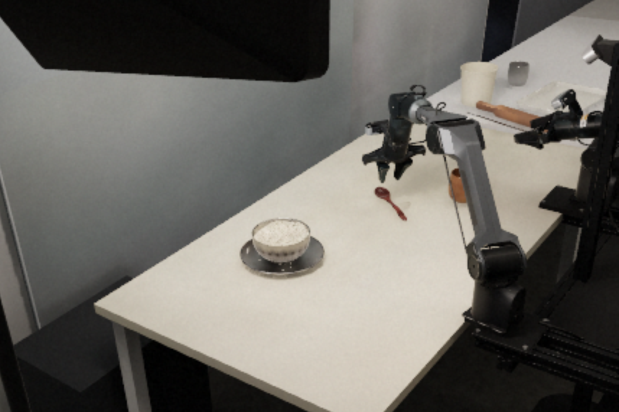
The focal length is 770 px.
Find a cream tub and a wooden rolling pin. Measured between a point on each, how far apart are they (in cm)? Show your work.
Cream tub: pixel (475, 77), depth ≈ 249.0 cm
Wooden rolling pin: pixel (515, 117), depth ≈ 237.9 cm
Offset across the image ≈ 17.7 cm
Depth offset = 249.0 − 237.9 = 11.1 cm
Total distance = √(offset across the image² + depth offset²) = √(17.7² + 11.1²) = 20.9 cm
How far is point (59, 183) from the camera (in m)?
1.931
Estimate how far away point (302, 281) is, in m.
1.722
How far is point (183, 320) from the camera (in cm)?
162.0
